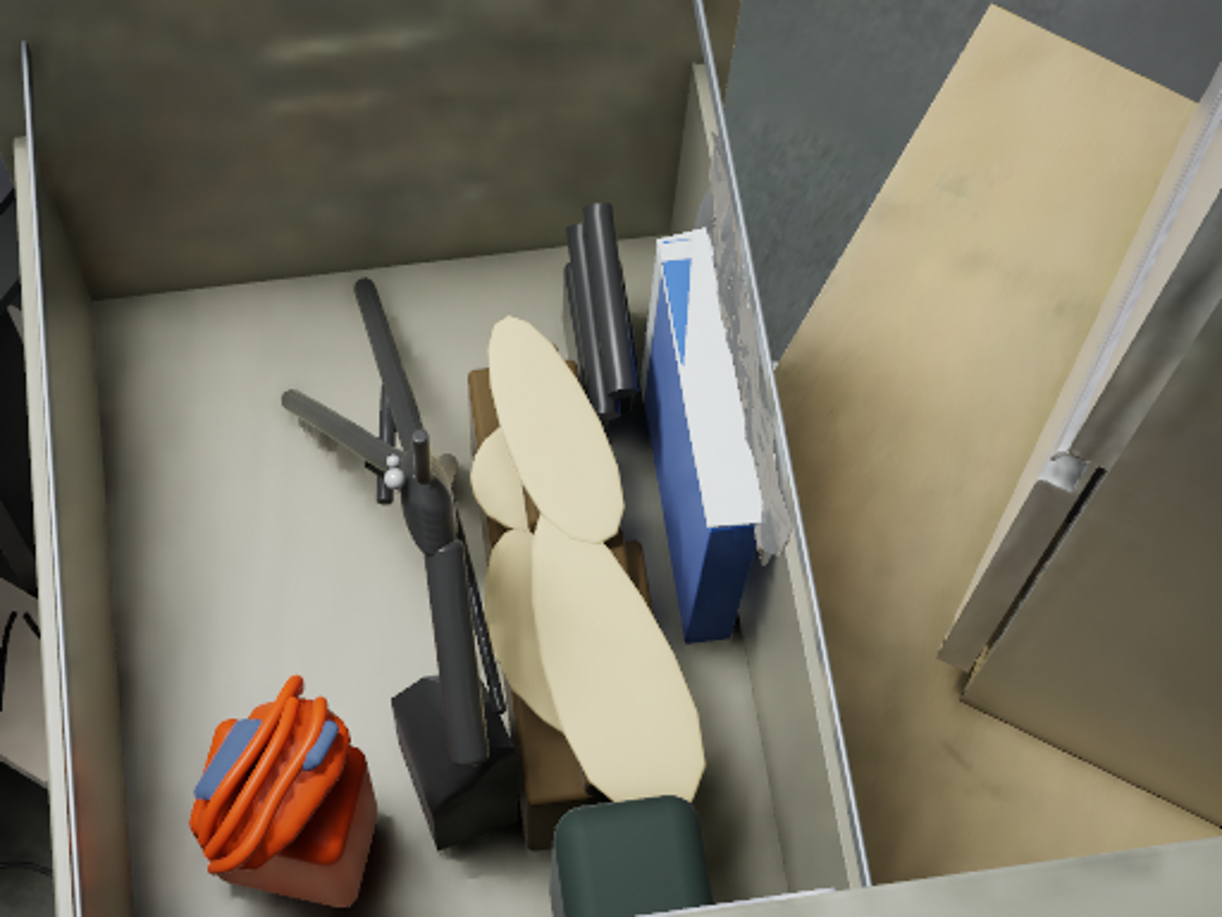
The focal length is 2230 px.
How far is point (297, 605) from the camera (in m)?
1.141
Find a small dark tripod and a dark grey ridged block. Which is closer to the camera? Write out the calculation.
Small dark tripod: at (435, 540), depth ≈ 92.4 cm
Dark grey ridged block: at (602, 302), depth ≈ 109.4 cm
Compare the depths: 92.4 < 109.4
Closer to the camera: small dark tripod
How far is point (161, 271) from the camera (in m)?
1.184
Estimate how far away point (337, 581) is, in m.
1.147
